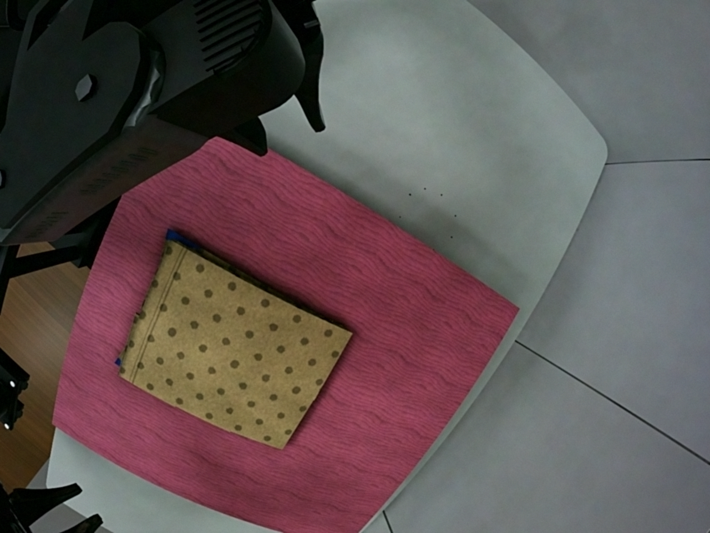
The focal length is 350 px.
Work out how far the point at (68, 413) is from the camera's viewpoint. 31.9 cm
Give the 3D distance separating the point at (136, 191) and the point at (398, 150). 32.8 cm
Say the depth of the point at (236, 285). 32.1 cm
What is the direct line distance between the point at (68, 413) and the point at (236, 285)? 31.1 cm
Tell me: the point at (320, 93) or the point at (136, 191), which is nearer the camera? The point at (136, 191)
